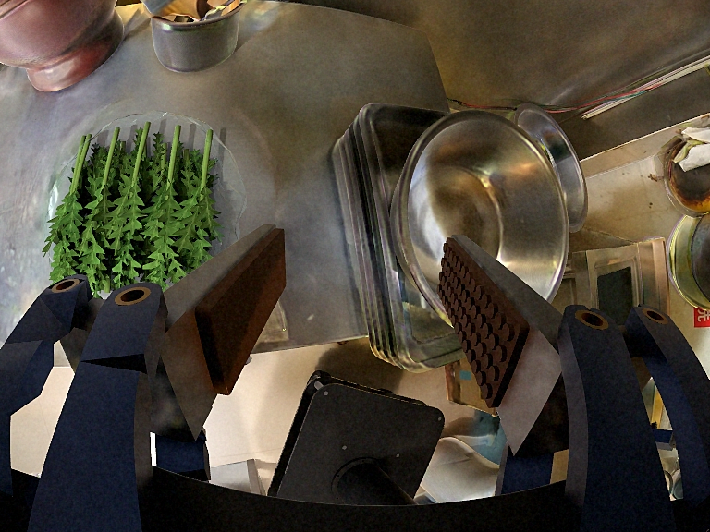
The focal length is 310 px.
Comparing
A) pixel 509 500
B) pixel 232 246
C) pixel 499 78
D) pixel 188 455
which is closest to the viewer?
pixel 509 500

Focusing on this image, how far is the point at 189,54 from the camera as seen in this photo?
0.31 metres

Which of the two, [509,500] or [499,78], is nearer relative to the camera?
[509,500]

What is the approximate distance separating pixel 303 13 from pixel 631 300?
138.3cm

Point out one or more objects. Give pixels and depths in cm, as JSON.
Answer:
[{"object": "metal container", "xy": [189, 43], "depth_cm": 29.0}, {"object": "green leafy stalk", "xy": [119, 220], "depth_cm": 27.5}]

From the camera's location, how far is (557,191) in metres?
0.31

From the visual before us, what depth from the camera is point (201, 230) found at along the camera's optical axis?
309 mm

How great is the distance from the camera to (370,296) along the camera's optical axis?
35.7 cm

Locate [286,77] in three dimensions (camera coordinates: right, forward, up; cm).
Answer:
(-10.6, 40.5, 29.0)

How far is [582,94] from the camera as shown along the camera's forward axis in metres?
0.79

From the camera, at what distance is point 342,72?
0.44 m

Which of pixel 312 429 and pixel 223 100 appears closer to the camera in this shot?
pixel 223 100

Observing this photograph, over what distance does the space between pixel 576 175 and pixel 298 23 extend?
1.09 meters

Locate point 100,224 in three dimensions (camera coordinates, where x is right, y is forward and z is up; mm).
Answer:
(-285, 262, 46)

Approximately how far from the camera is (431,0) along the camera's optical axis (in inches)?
19.00

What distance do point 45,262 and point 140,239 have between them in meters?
0.17

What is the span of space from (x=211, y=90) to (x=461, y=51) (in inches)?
25.92

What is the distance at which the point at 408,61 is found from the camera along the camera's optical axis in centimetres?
49.9
